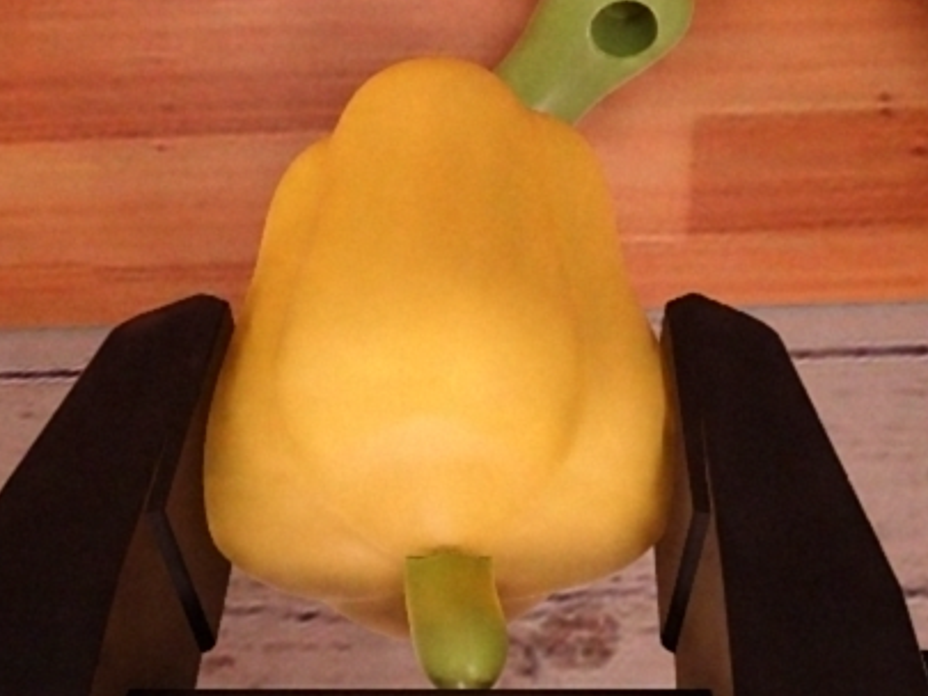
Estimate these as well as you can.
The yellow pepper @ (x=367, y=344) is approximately 2.0 inches in width.
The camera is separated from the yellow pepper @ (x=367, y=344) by 3.8 inches.
